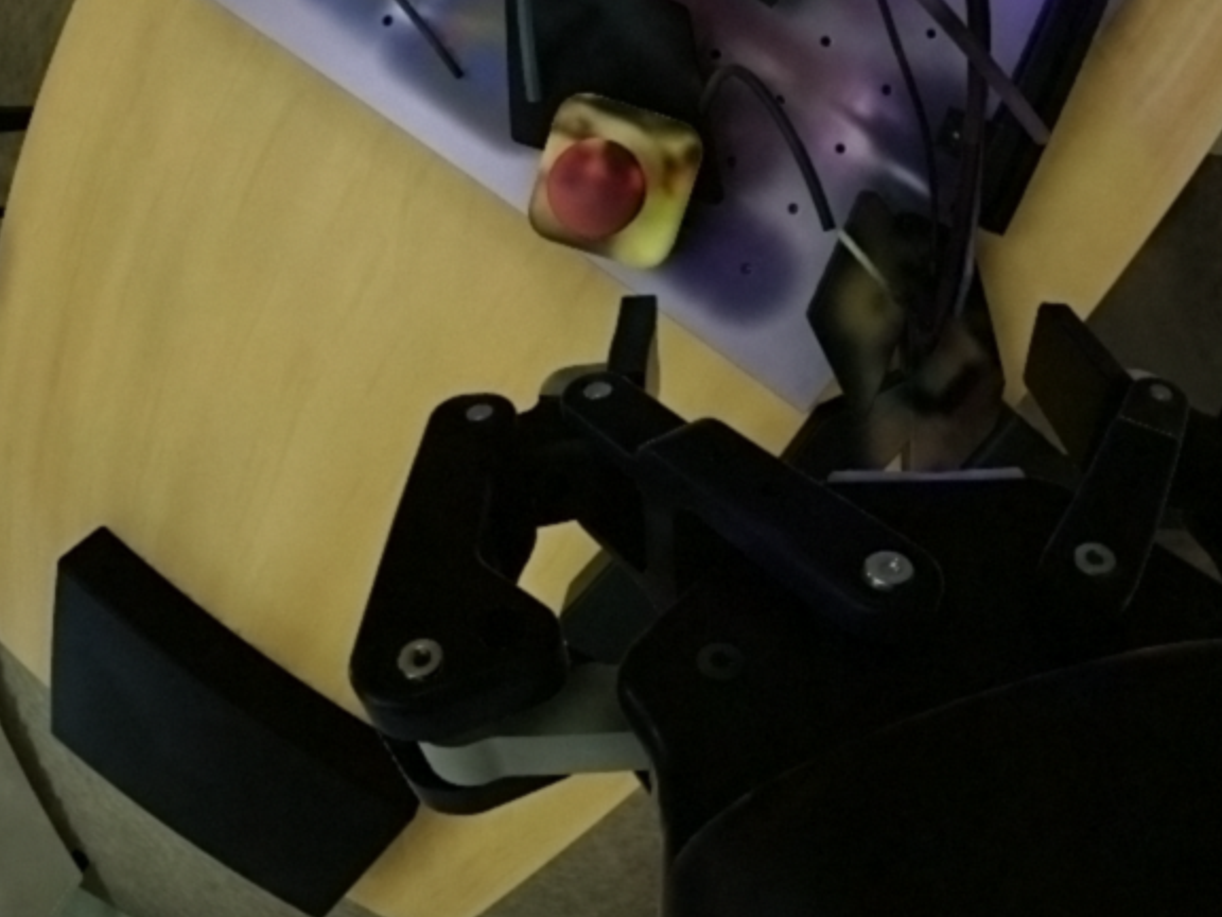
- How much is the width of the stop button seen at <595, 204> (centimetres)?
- 6.9 cm
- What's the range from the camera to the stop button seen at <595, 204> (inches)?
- 11.0 in
